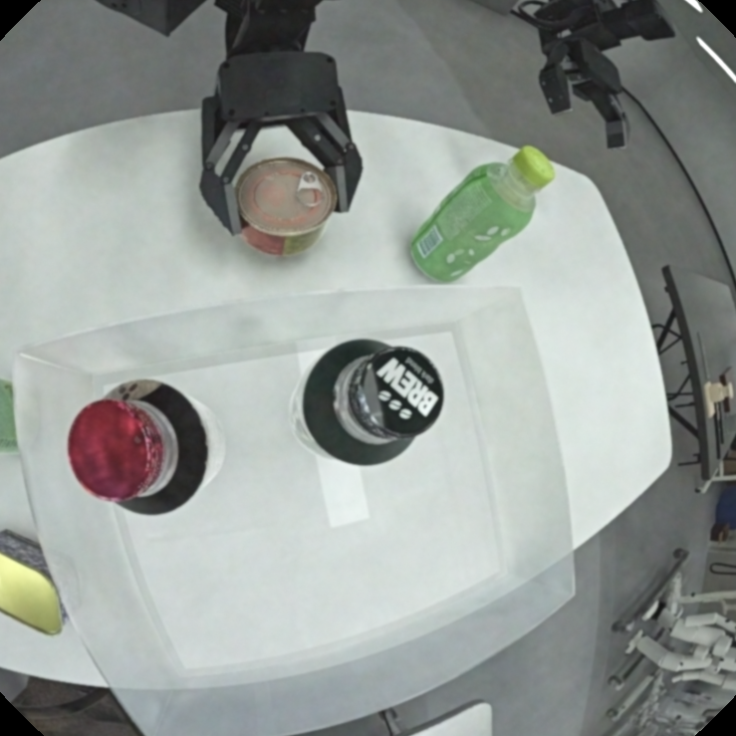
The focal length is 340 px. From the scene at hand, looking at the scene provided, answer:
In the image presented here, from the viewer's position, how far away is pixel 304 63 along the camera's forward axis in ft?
0.507

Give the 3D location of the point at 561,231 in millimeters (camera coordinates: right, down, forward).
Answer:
(281, -198, 411)

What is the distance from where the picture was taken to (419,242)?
0.287m

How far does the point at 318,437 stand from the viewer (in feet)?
0.512

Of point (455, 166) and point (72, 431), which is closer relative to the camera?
point (72, 431)

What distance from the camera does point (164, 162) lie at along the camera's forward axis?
0.248 metres

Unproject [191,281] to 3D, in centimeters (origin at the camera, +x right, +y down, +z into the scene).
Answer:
(-14.2, -6.9, 24.1)

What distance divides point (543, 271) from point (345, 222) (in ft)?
0.832

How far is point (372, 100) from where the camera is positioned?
143.6cm

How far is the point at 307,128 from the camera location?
192 millimetres

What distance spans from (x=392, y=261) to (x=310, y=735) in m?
1.605

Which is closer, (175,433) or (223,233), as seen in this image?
(175,433)

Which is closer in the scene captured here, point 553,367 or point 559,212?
point 553,367

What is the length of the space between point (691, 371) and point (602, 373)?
802mm

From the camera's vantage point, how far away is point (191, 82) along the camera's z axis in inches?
44.28

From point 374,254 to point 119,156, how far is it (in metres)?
0.292

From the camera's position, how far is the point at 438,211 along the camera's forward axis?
252 mm
